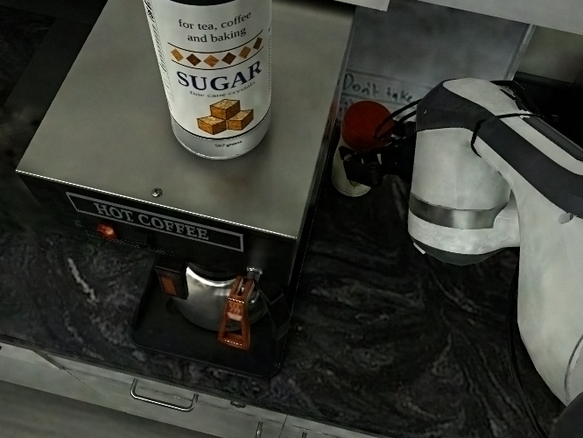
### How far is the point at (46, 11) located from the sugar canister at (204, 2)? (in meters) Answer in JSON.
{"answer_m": 0.925}

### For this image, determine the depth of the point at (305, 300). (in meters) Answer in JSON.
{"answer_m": 0.858}

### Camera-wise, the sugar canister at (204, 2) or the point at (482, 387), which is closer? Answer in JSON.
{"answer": "sugar canister at (204, 2)"}

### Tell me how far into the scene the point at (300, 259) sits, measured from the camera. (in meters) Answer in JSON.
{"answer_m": 0.839}

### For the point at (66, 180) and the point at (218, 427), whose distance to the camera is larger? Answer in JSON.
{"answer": "point at (218, 427)"}

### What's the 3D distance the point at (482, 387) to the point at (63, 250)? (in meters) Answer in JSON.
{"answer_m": 0.661}

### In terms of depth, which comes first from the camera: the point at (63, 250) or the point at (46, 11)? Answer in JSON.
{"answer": "point at (63, 250)"}

